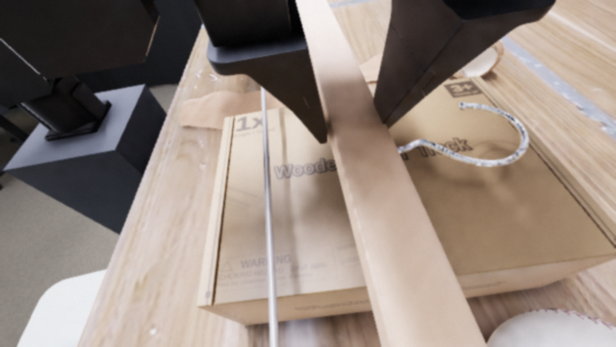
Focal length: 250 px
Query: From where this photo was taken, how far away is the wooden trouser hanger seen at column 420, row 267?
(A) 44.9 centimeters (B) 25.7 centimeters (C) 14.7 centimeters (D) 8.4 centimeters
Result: (D)
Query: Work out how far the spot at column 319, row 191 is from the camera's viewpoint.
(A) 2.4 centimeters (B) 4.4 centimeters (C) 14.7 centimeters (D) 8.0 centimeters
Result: (C)
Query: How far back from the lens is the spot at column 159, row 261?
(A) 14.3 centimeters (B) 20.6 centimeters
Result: (B)
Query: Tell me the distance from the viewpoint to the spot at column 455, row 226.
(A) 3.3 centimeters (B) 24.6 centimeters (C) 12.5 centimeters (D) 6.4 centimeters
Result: (C)
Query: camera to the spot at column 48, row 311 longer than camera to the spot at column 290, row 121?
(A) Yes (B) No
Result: (A)
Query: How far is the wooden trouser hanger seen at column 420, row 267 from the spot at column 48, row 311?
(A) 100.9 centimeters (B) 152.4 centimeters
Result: (A)
